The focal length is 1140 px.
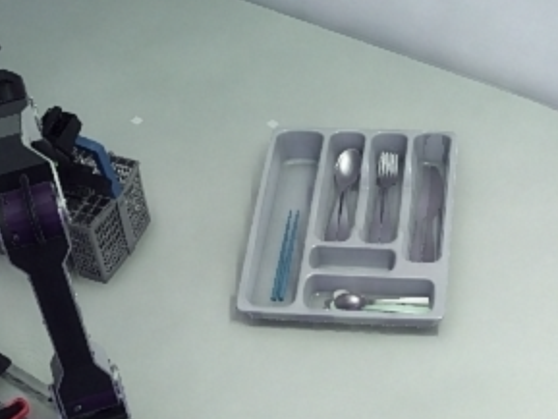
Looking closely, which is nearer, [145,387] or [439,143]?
[145,387]

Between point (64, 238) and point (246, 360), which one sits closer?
point (64, 238)

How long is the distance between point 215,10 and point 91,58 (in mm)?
250

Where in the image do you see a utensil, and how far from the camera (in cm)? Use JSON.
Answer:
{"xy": [358, 302], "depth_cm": 155.7}

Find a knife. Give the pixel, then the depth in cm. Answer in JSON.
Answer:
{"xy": [437, 192], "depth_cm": 172.4}

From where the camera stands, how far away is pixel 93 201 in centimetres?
166.0

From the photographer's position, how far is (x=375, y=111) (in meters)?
1.888

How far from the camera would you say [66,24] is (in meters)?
2.156

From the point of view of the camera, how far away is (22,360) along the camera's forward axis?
5.185 ft

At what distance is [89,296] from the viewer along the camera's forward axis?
165.4 cm

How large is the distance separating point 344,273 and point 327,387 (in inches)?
6.71

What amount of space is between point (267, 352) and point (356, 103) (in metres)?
0.538

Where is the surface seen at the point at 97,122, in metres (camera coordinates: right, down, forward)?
(-0.308, -0.147, 1.938)

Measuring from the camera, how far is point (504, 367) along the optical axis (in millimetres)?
1489

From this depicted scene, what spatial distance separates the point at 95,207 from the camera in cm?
166.8

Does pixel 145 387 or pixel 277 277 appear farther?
pixel 277 277

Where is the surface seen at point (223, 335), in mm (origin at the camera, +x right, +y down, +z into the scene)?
(-78, 175, 1577)

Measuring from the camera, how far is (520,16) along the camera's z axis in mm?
1790

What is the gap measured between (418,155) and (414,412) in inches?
18.41

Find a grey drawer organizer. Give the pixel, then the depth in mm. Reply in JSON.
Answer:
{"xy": [333, 269], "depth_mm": 1632}
